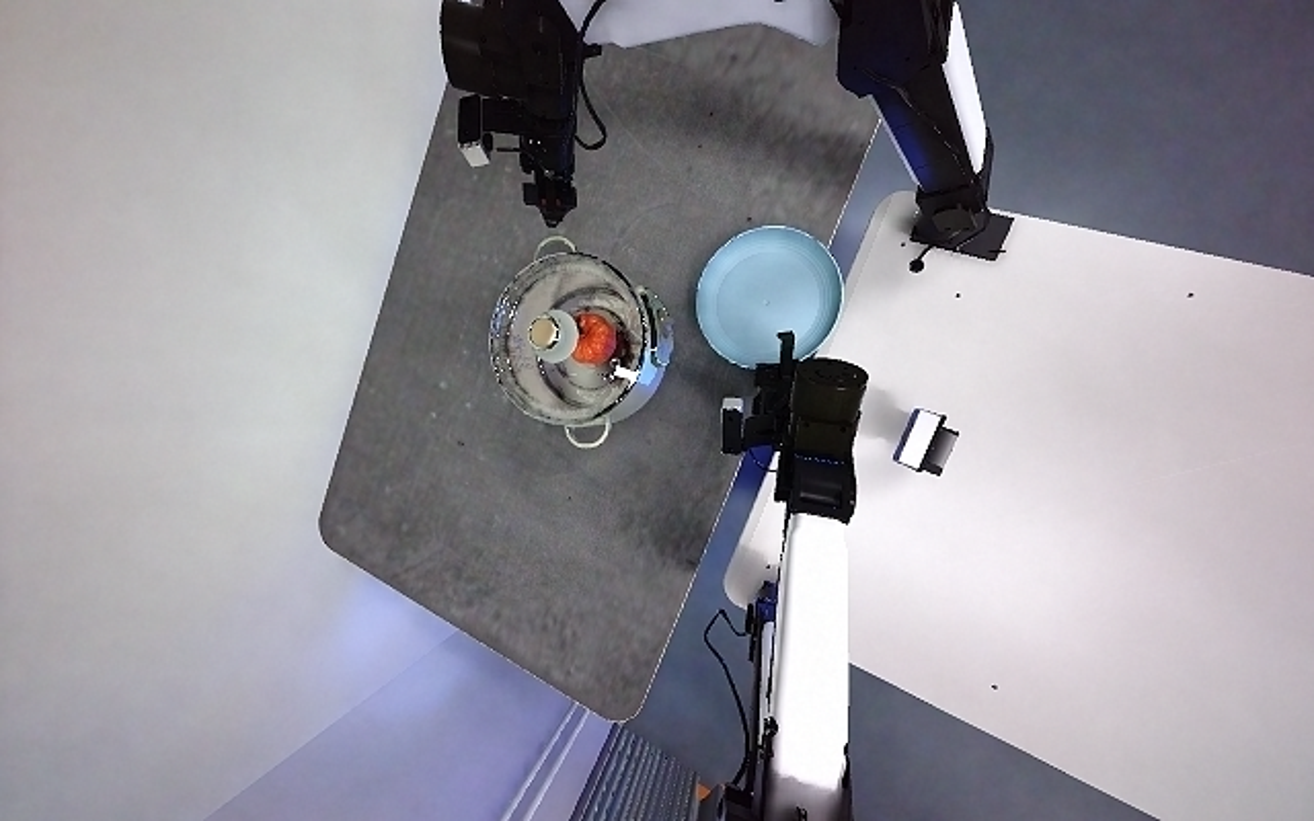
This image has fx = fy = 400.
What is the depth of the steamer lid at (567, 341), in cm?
54.7
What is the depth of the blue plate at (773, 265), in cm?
53.5
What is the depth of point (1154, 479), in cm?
49.9
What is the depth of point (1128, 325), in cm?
50.5
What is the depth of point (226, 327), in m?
0.602
